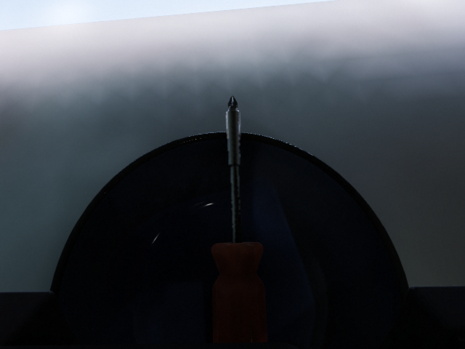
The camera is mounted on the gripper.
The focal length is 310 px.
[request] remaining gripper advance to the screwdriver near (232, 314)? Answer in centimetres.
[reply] 1.9 cm
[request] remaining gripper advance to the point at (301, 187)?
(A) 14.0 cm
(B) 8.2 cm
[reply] (B)
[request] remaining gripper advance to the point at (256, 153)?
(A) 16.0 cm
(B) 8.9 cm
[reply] (B)
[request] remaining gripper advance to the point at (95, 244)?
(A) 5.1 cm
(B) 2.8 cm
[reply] (A)
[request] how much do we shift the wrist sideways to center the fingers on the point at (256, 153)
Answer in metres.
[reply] right 0.016 m
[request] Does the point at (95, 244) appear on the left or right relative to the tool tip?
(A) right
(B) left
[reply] (B)
